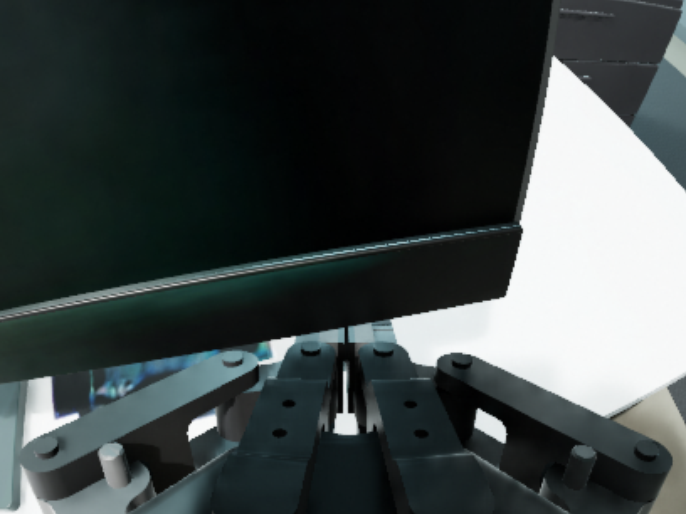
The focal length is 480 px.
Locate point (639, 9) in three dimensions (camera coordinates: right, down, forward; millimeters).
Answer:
(784, -680, 1012)

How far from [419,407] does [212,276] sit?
55 millimetres

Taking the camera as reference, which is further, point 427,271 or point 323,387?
point 427,271

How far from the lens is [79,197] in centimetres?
9.0

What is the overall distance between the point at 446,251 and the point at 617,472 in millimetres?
65

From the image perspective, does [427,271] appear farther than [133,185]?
Yes

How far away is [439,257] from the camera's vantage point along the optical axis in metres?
0.118

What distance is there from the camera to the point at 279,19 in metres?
0.077

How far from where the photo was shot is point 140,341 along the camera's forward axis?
0.378ft

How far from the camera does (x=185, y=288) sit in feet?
0.353

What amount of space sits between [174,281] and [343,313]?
0.044 metres

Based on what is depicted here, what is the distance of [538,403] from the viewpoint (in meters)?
0.092

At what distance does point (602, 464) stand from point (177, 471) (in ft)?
0.281

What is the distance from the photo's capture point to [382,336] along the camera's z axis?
0.441 feet

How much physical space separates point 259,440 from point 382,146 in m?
0.062

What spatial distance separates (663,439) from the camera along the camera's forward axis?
952mm

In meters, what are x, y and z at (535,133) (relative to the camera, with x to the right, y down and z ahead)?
(0.044, -0.029, 0.103)

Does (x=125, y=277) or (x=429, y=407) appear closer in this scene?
(x=429, y=407)

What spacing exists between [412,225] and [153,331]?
6.9 centimetres

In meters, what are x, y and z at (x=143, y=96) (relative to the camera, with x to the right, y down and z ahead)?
(-0.036, -0.030, 0.080)

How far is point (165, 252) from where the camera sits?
0.104 m
